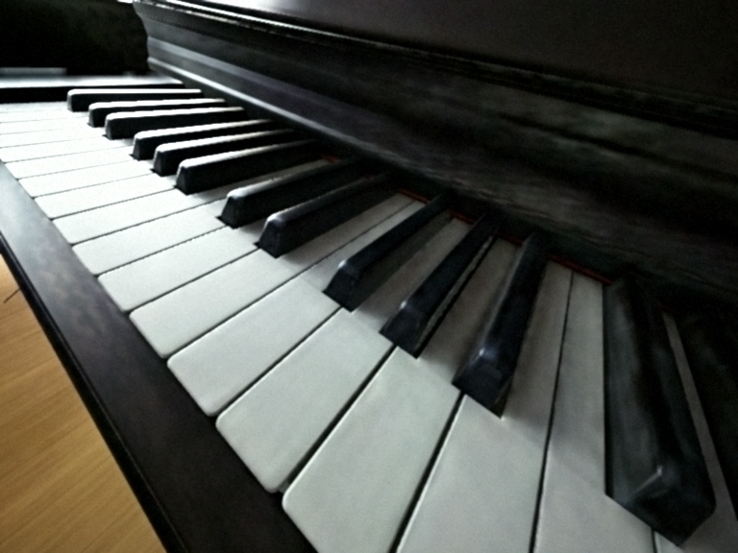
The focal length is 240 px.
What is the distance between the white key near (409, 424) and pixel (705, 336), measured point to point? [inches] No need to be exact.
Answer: They're about 5 inches apart.
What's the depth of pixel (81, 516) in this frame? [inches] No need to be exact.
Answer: 21 inches, roughly.
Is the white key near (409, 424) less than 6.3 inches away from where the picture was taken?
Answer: yes
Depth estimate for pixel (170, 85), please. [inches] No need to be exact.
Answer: I'd say 10 inches.
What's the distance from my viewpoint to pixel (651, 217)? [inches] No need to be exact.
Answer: I'd estimate 4 inches.
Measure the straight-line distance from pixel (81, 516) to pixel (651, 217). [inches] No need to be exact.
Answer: My estimate is 41 inches.
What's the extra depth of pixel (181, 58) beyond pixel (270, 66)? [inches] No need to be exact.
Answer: Around 2 inches, I think.
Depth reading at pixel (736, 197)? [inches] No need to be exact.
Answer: It's 4 inches away.
